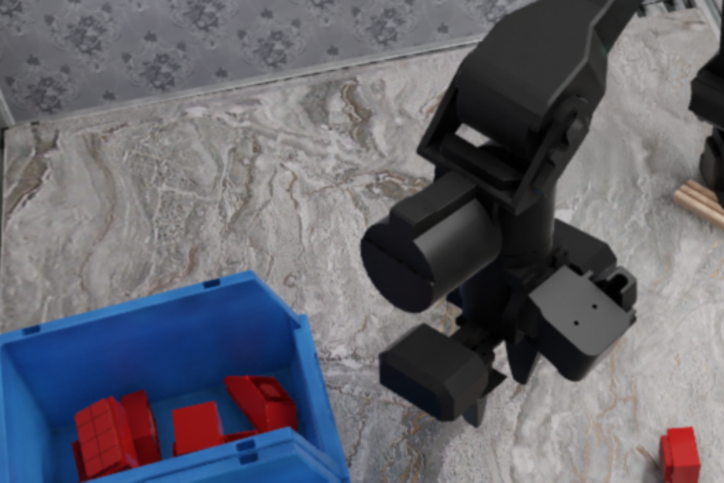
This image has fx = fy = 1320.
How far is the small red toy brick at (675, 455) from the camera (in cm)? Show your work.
Actual size ≈ 2.9 cm
Opposite edges: (659, 457), (697, 454)
Apparent size = √((697 − 659)² + (457 − 454)²) = 38 px
Distance from the camera = focal length × actual size ÷ apparent size = 1320 × 2.9 ÷ 38 = 100.7 cm
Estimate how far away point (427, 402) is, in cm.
80.9
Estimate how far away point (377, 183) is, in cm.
117.8
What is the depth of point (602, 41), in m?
0.759
